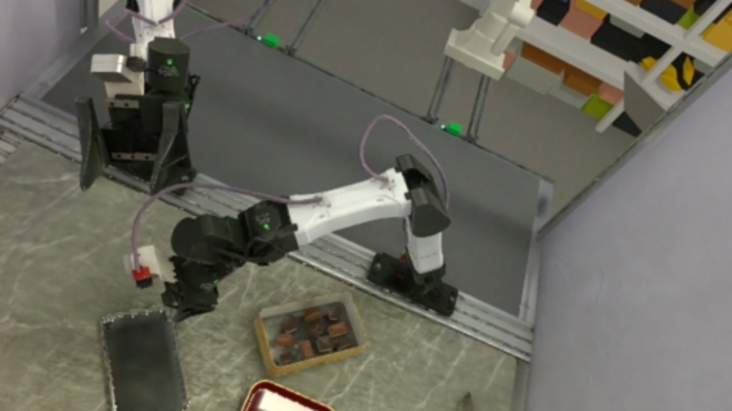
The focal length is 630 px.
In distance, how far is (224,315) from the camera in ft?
3.904

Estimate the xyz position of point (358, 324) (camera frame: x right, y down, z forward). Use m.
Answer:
(-0.013, 0.231, 1.232)

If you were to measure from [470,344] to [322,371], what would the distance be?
0.333m

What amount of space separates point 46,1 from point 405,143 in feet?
2.784

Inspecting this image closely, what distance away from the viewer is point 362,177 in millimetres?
1478

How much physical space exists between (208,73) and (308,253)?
1.700 feet

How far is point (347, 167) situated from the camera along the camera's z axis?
147.9 centimetres

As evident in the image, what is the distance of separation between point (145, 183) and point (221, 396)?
464mm

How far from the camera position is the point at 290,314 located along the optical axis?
1232 mm

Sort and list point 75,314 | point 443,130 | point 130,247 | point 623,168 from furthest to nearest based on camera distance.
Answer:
point 443,130 → point 623,168 → point 130,247 → point 75,314

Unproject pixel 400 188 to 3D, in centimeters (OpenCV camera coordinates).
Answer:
(5.1, -2.6, 92.9)

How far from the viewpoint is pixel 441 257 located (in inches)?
46.51

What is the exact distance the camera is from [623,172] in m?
1.291

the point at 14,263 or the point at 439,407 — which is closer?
the point at 14,263

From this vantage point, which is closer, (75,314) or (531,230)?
(75,314)

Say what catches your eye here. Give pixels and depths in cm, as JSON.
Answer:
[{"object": "shallow rectangular tray", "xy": [139, 379], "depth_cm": 108.2}]

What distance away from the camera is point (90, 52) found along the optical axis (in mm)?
1412

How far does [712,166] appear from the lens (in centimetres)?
100.5
